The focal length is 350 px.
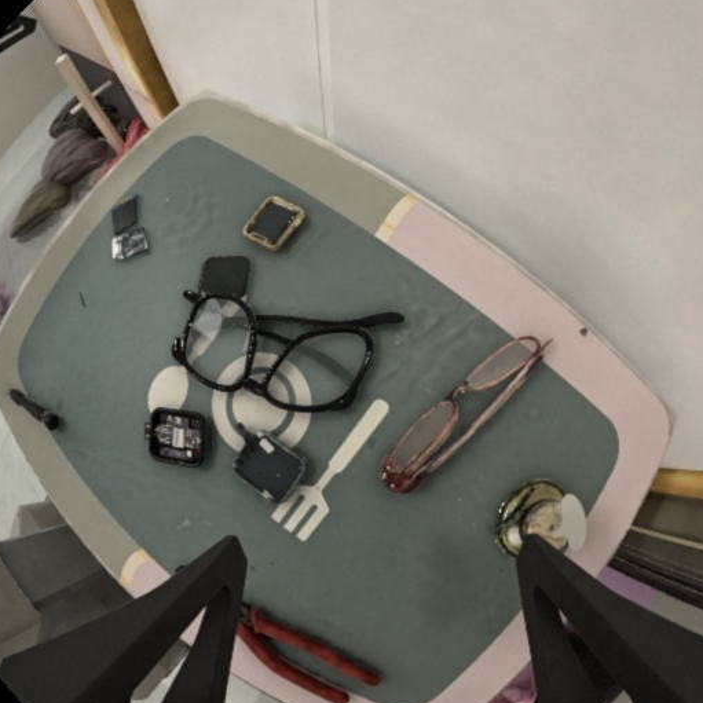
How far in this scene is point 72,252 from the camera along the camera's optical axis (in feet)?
0.872

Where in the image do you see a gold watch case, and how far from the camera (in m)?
(270, 227), 0.251 m

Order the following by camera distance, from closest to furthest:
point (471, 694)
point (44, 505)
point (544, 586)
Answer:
point (544, 586) < point (471, 694) < point (44, 505)

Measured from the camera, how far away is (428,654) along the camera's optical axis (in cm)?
18.9

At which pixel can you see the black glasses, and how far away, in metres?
[307, 368], 0.228 metres

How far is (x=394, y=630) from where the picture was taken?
0.196m

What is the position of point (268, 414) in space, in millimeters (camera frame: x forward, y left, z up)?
(231, 57, -43)

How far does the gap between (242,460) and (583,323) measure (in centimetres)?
28.3

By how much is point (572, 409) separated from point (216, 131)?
0.416 meters

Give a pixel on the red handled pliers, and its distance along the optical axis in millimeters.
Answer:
[253, 640], 185 millimeters

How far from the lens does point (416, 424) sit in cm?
22.2

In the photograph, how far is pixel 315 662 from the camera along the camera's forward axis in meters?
0.190

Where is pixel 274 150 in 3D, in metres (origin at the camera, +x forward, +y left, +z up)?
(0.278, 0.075, 0.184)

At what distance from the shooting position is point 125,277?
0.841 ft

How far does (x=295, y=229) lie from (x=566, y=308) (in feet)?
0.749

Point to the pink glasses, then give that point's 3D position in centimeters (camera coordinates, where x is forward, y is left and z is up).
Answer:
[443,417], at (21.1, -5.8, -4.2)

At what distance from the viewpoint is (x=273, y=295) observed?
0.248m

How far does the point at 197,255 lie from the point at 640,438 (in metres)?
0.405

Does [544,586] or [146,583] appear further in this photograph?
[146,583]

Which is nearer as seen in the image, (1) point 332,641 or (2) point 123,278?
(1) point 332,641

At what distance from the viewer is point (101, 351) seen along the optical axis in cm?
24.4
